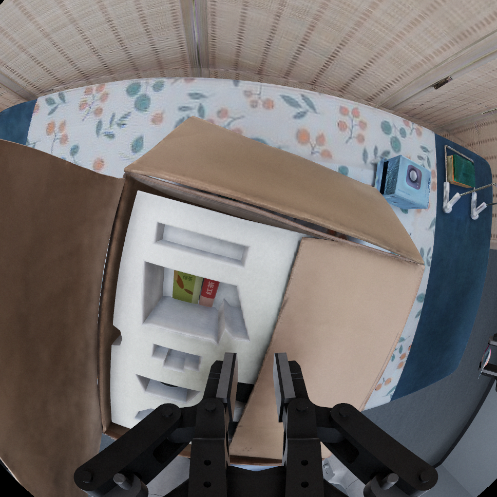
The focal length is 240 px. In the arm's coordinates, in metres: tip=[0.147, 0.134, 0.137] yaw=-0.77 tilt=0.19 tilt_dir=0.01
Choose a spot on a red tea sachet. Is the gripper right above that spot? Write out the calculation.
Red tea sachet: at (205, 297)
Where the gripper would land: (241, 310)
Error right in the picture ≈ -0.039 m
Error up in the picture ≈ -0.010 m (measured parallel to the ground, though from here the point appears above the landing spot)
Picture right, in the arm's axes = (cos(yaw), sin(yaw)) = (cos(-0.77), sin(-0.77)) = (0.718, -0.696)
Picture up, in the arm's axes = (-sin(yaw), cos(yaw)) = (0.696, 0.718)
Move = error right × picture right + error up × picture up = -0.039 × (0.718, -0.696) + (-0.010) × (0.696, 0.718) = (-0.035, 0.020) m
Target = tip + move = (0.147, 0.134) + (-0.035, 0.020) = (0.112, 0.154) m
Distance to move = √((-0.035)² + 0.020²) = 0.040 m
Lined up (within 0.02 m)? 0.040 ≥ 0.02, so no
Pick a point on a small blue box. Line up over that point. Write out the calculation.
Small blue box: at (399, 170)
Where the gripper would land: (241, 310)
Error right in the picture ≈ 0.261 m
Error up in the picture ≈ 0.167 m
Picture right, in the arm's axes = (cos(yaw), sin(yaw)) = (cos(-0.77), sin(-0.77)) = (0.718, -0.696)
Picture up, in the arm's axes = (-sin(yaw), cos(yaw)) = (0.696, 0.718)
Move = error right × picture right + error up × picture up = 0.261 × (0.718, -0.696) + 0.167 × (0.696, 0.718) = (0.304, -0.062) m
Target = tip + move = (0.147, 0.134) + (0.304, -0.062) = (0.451, 0.072) m
Distance to move = √(0.304² + (-0.062)²) = 0.310 m
Already lined up (within 0.02 m)? 0.310 ≥ 0.02, so no
